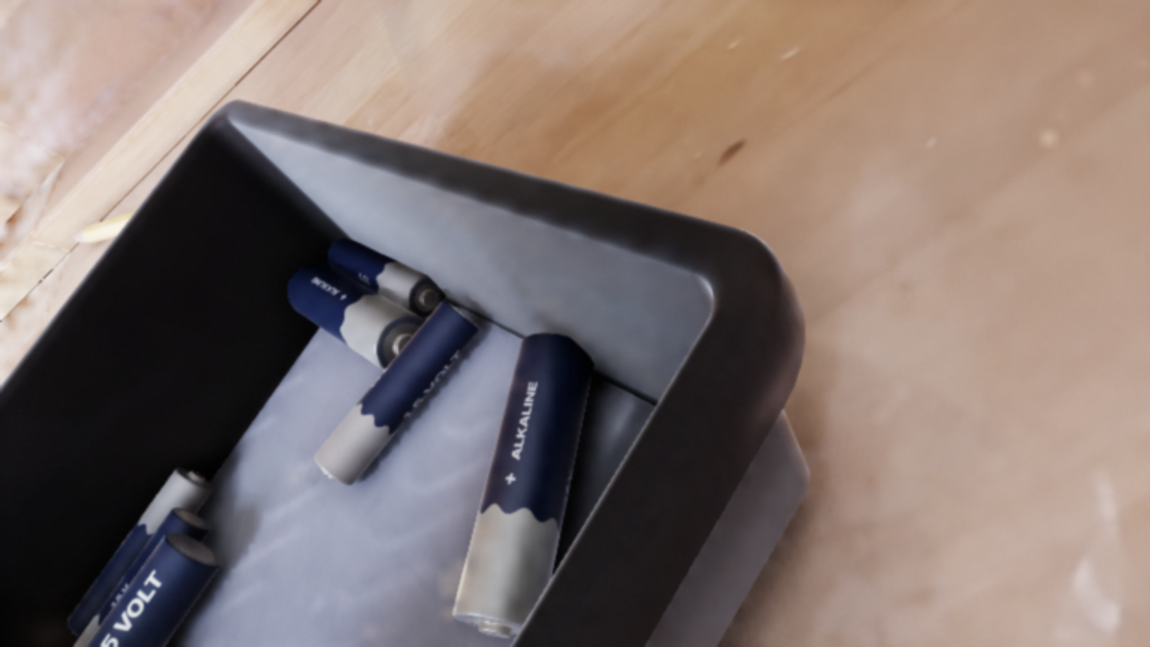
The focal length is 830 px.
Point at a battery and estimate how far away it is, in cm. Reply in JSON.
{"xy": [448, 339], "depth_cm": 17.2}
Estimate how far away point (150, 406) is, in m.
0.200
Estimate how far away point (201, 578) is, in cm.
18.4
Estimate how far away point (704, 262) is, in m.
0.084
